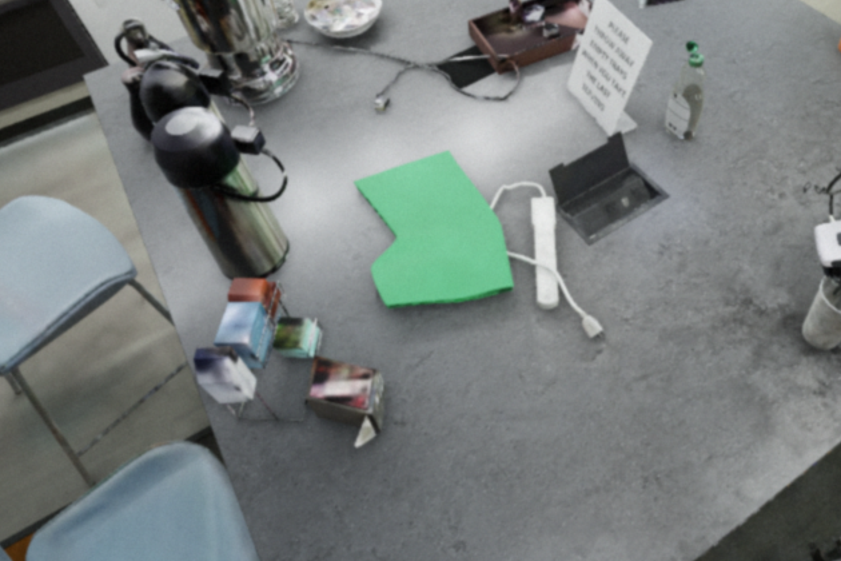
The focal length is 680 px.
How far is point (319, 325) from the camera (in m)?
1.29
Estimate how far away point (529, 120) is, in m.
1.65
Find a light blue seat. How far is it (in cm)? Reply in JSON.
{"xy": [58, 278], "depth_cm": 186.3}
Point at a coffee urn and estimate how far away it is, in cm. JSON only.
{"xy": [246, 10], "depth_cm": 154.7}
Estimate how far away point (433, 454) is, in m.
1.16
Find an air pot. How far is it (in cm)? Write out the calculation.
Position in the image: (224, 199)
Edges: (187, 213), (278, 159)
Apparent size = √((278 - 187)² + (213 - 159)²) = 106 px
Actual size ≈ 18.9 cm
Depth = focal length × actual size / apparent size = 680 × 18.9 / 106 = 121.2 cm
